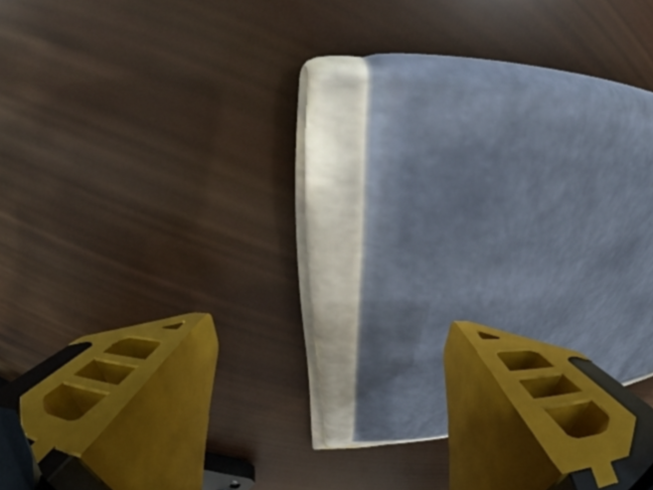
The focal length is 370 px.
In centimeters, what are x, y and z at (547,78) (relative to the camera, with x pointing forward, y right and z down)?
(7.6, 5.5, -4.2)

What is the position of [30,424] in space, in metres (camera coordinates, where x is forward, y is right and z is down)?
(0.039, -0.045, 0.027)

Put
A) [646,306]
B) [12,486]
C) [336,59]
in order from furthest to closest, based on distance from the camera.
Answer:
[646,306]
[336,59]
[12,486]

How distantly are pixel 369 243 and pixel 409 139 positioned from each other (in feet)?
0.093

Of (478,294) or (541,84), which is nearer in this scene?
(541,84)

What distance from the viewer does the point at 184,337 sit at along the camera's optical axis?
0.078 metres

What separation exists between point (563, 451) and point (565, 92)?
82 millimetres

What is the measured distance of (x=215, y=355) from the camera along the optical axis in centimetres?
10.0

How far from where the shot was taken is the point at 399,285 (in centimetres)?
10.3

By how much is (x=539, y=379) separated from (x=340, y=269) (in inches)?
2.22

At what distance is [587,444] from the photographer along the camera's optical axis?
3.9 cm

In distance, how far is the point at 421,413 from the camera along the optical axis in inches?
5.84

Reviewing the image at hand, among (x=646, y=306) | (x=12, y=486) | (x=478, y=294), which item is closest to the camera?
(x=12, y=486)

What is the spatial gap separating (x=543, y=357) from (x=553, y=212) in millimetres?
48

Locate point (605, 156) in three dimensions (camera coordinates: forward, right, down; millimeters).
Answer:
(86, 82, -26)

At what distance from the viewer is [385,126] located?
78mm

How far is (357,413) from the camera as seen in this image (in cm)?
14.6

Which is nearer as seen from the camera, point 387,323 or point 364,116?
point 364,116

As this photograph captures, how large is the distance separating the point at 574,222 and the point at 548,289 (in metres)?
0.027

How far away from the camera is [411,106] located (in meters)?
0.076

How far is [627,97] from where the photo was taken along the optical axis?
77mm

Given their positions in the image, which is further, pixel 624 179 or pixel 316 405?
pixel 316 405

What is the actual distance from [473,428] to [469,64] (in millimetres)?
81
